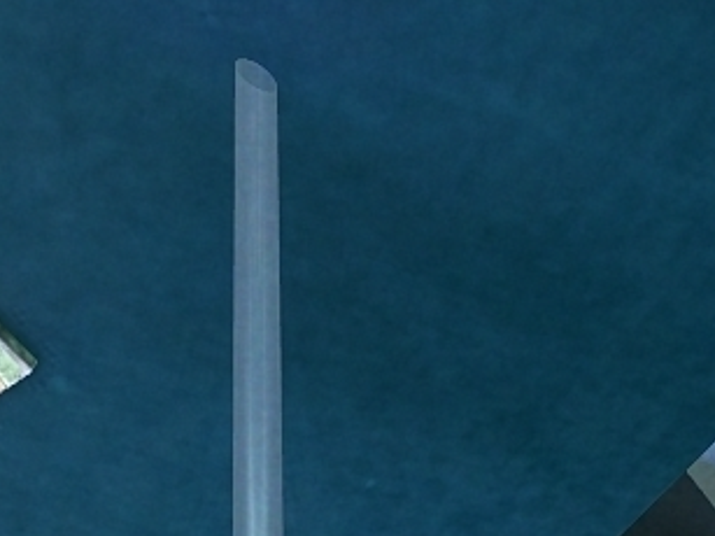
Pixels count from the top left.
In camera coordinates, pixel x=343, y=147 has a depth of 25.9 centimeters.
Pixel x=387, y=138 sits 25.9 centimeters from the camera.
The depth of pixel x=105, y=138 is 24.6 centimeters.
Given pixel x=629, y=127 and pixel x=646, y=485, the farther one from the lens is pixel x=646, y=485.
Measured from the camera, pixel x=152, y=43 is 23.0 centimeters away.
